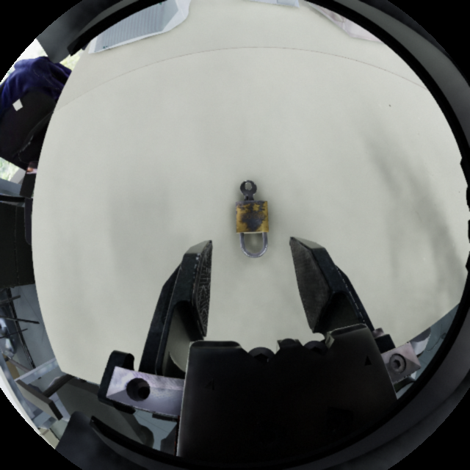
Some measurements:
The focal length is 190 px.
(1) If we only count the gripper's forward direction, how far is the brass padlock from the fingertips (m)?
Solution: 0.037 metres or so.
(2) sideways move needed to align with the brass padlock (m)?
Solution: About 0.006 metres right, I think.
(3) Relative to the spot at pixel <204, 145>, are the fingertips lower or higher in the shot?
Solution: In the shot, the fingertips appear lower than the spot at pixel <204, 145>.
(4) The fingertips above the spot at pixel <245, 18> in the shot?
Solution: No.
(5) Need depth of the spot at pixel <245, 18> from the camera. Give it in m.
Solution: Around 0.177 metres.
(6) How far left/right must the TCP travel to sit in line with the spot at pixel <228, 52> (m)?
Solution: Just about 0.017 metres left.
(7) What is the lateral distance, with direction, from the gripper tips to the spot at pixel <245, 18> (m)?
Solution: About 0.011 metres right.
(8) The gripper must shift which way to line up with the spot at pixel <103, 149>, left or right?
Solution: left
